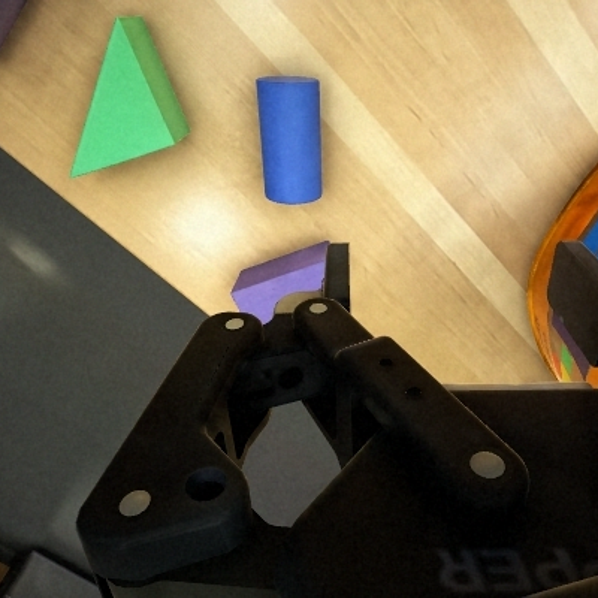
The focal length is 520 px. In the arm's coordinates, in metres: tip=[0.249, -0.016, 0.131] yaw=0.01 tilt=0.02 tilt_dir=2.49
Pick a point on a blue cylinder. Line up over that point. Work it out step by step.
Blue cylinder: pixel (292, 169)
Where the gripper would land: (401, 127)
Gap right in the picture ≈ -0.072 m
Gap up in the picture ≈ -0.017 m
Picture right, in the arm's axes = (cos(yaw), sin(yaw)) = (cos(0.01), sin(0.01)) = (1.000, 0.010)
Picture up, in the arm's axes = (-sin(yaw), cos(yaw)) = (-0.010, 1.000)
Move = gap right × picture right + gap up × picture up = -0.072 × (1.000, 0.010) + (-0.017) × (-0.010, 1.000) = (-0.072, -0.018) m
Target = tip + move = (0.249, -0.016) + (-0.072, -0.018) = (0.177, -0.034) m
Length of the move = √((-0.072)² + (-0.018)²) = 0.074 m
Lined up to begin with (within 0.02 m)? 0.074 ≥ 0.02, so no
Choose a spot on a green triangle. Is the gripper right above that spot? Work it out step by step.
Green triangle: pixel (123, 90)
Where the gripper would land: (401, 127)
Gap right in the picture ≈ -0.169 m
Gap up in the picture ≈ 0.031 m
Picture right, in the arm's axes = (cos(yaw), sin(yaw)) = (cos(0.01), sin(0.01)) = (1.000, 0.010)
Picture up, in the arm's axes = (-sin(yaw), cos(yaw)) = (-0.010, 1.000)
Move = gap right × picture right + gap up × picture up = -0.169 × (1.000, 0.010) + 0.031 × (-0.010, 1.000) = (-0.169, 0.029) m
Target = tip + move = (0.249, -0.016) + (-0.169, 0.029) = (0.080, 0.013) m
Length of the move = √((-0.169)² + 0.029²) = 0.171 m
Lined up (within 0.02 m)? 0.171 ≥ 0.02, so no
